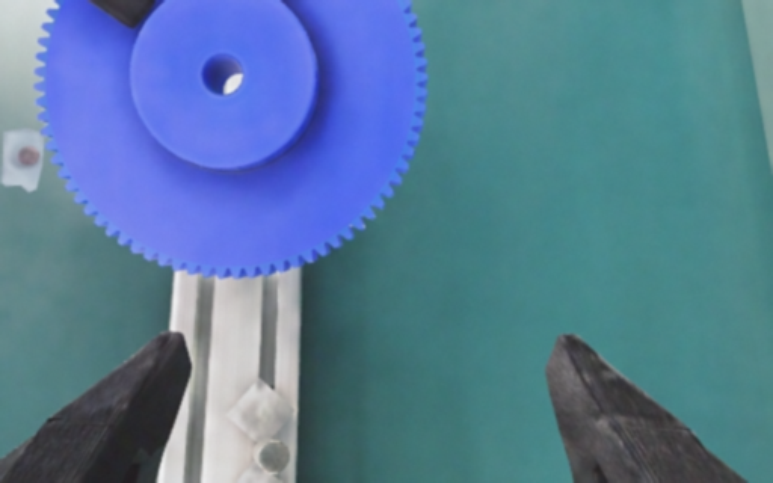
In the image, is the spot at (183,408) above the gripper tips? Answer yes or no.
No.
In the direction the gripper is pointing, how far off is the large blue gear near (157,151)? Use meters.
0.089
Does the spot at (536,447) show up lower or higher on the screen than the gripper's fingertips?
Lower.
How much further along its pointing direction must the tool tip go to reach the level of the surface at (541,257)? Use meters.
0.201
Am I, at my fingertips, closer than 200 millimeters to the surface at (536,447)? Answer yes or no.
No.
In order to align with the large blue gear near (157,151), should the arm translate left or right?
left
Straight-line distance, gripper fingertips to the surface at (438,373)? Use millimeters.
239
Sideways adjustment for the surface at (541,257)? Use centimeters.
9.5 to the right
